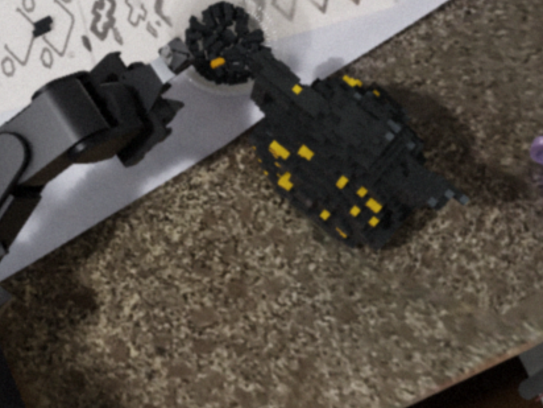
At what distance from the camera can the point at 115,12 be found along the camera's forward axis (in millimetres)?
1311

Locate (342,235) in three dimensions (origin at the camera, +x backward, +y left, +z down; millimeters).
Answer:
(-1251, -77, 35)

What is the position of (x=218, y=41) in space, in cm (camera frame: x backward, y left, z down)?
(-129.3, 6.2, -18.8)

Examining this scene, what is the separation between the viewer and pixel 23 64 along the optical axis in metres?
1.289

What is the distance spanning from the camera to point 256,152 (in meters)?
1.247

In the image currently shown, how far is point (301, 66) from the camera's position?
1.316 meters

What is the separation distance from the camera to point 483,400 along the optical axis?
2033 mm

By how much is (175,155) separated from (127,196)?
0.074 m

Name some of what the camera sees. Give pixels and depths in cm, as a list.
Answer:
- round black model [376, 182]: 114.3 cm

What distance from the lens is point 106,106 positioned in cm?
105.5

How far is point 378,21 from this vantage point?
4.383ft

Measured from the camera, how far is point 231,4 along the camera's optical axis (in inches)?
51.60

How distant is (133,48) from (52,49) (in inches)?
3.79

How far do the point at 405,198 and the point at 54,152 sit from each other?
0.356 metres
